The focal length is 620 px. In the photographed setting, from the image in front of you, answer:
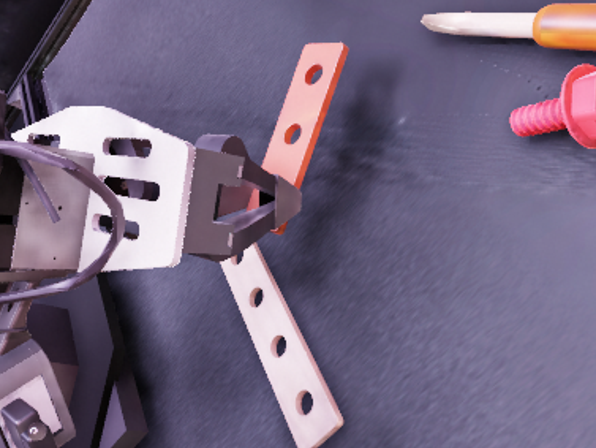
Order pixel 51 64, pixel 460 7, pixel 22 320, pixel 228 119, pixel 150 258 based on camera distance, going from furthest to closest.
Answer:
pixel 51 64 → pixel 228 119 → pixel 460 7 → pixel 22 320 → pixel 150 258

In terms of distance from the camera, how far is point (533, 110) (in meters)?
0.270

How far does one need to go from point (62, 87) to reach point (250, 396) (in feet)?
1.575

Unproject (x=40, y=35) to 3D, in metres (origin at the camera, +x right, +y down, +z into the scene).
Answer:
(-0.314, -0.229, 0.742)

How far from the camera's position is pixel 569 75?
0.246m

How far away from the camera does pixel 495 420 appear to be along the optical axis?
26.3 centimetres

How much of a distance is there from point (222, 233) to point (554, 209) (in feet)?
0.479

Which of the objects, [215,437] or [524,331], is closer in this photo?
[524,331]

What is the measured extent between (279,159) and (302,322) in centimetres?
9.1

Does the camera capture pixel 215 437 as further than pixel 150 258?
Yes

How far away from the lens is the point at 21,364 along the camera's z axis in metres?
0.227

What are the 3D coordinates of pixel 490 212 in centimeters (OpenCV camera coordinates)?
(8.9, -0.5, 28.9)

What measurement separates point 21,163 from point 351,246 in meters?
0.180

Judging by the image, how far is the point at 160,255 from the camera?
208 mm

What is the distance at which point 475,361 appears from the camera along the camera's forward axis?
0.276 m

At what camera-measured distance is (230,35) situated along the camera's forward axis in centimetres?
48.5

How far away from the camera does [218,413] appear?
0.375m
